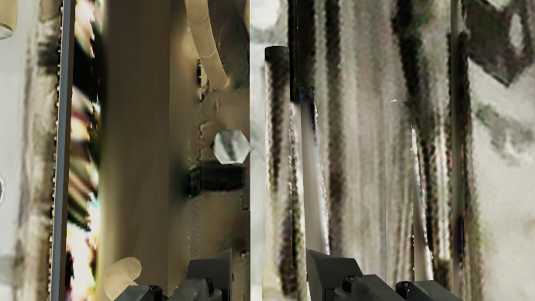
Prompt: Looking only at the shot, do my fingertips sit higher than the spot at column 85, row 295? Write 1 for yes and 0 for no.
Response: 1

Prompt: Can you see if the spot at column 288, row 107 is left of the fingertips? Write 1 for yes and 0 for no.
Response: 0

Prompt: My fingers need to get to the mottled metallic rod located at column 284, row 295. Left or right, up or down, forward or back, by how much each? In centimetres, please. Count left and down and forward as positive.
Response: (-0.9, 3.3, 4.9)

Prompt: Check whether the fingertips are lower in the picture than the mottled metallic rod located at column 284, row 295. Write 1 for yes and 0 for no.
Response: 0

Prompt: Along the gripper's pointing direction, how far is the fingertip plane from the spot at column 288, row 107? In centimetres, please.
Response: 7.5

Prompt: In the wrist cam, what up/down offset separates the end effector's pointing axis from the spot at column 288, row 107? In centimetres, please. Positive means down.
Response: -4.8

